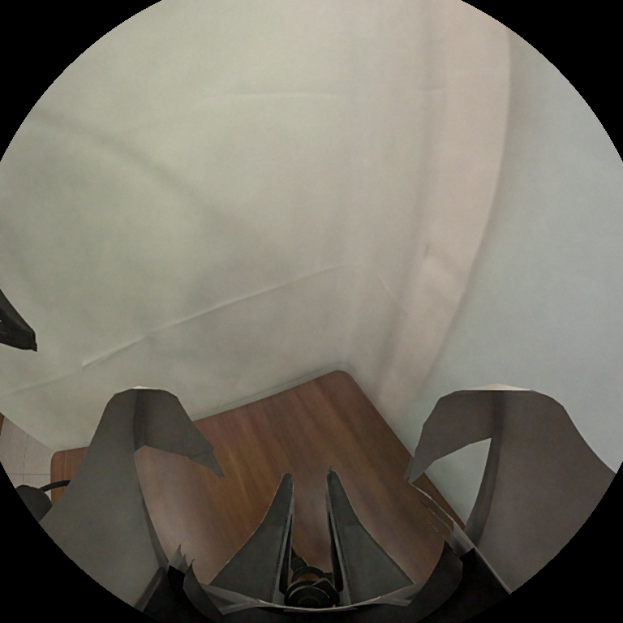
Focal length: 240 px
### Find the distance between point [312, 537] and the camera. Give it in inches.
Maybe 7.0 inches.

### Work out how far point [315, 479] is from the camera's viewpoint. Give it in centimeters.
It's roughly 23.4 centimeters from the lens.

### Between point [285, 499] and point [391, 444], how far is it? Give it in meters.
Looks like 0.243 meters.

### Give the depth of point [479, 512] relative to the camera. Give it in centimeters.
1.3 centimeters.

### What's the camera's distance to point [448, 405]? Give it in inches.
Its depth is about 0.6 inches.

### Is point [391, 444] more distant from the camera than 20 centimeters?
Yes.

